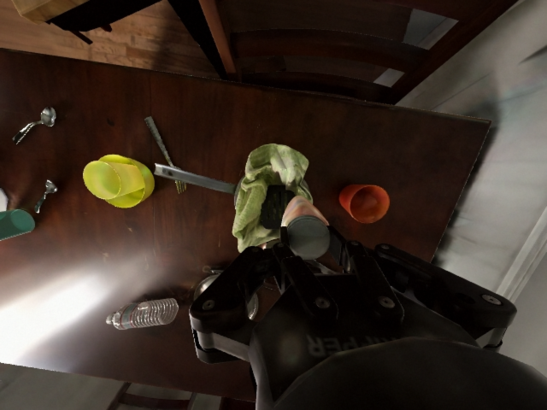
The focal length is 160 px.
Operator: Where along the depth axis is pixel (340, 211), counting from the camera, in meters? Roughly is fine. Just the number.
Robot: 0.41
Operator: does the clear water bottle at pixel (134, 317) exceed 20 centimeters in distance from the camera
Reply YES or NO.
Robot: YES
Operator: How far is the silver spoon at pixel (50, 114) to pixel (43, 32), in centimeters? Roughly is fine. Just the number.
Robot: 138
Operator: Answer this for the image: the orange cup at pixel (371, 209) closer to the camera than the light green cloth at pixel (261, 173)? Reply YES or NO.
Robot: NO
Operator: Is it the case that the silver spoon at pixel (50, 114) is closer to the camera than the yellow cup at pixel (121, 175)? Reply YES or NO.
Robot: NO
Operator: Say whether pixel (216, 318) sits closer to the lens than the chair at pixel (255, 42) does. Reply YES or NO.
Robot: YES
